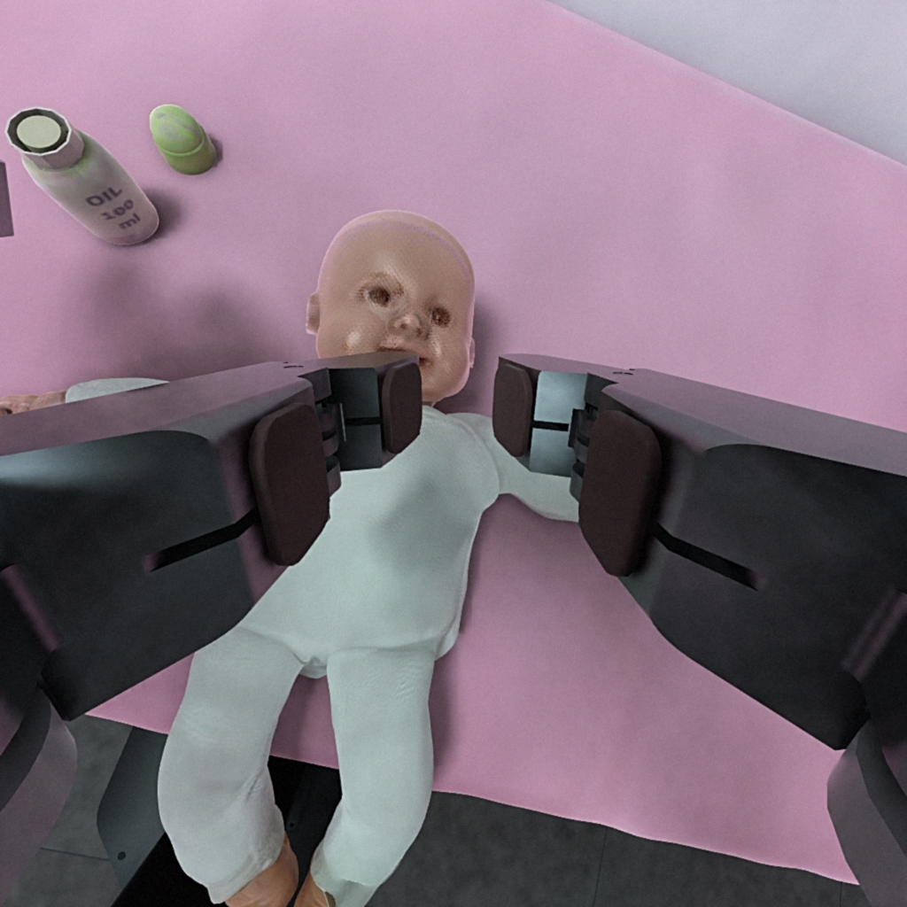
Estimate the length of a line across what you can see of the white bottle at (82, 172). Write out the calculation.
Physical size ≈ 5.4 cm
Edge pixels: (56, 202), (105, 148)
Size in pixels = √((105 − 56)² + (202 − 148)²) = 73 px
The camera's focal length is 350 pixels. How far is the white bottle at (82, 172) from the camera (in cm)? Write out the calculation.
Distance = focal length × physical size / size in pixels = 350 × 5.4 / 73 = 25.9 cm
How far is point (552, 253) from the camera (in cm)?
36.0
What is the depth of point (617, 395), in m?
0.07
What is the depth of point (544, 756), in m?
0.28
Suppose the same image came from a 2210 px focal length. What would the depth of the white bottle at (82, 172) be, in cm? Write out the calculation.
Distance = focal length × physical size / size in pixels = 2210 × 5.4 / 73 = 163.5 cm
